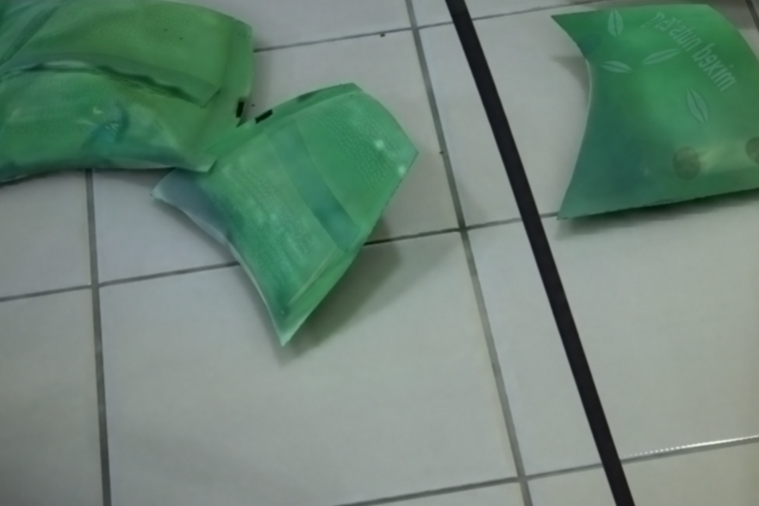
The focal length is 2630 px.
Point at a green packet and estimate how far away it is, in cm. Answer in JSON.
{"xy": [335, 183], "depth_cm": 76.8}
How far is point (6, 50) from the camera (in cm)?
85.0
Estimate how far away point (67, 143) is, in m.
0.82
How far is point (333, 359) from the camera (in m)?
0.75
